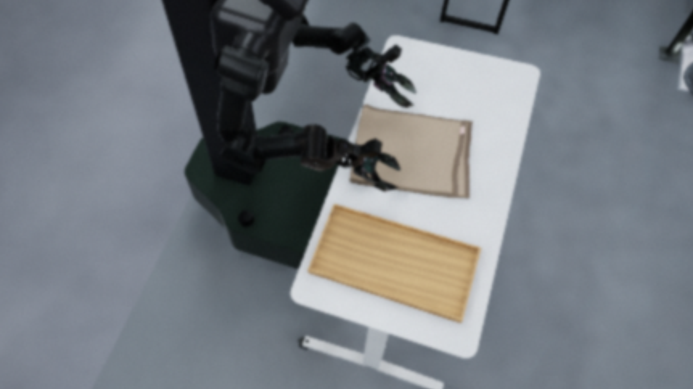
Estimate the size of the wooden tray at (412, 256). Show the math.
True span ≈ 48.7 cm
Edge pixels: (323, 237), (469, 284)
Apparent span = sqrt((469 - 323)^2 + (284 - 237)^2) = 153 px
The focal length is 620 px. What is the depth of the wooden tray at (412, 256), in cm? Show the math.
Distance = focal length * true span / apparent span = 620 * 48.7 / 153 = 197.3 cm
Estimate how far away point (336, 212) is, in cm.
209.4
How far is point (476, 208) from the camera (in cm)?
207.7
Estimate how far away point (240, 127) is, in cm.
195.3
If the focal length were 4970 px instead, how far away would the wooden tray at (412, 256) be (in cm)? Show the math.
Distance = focal length * true span / apparent span = 4970 * 48.7 / 153 = 1582.0 cm
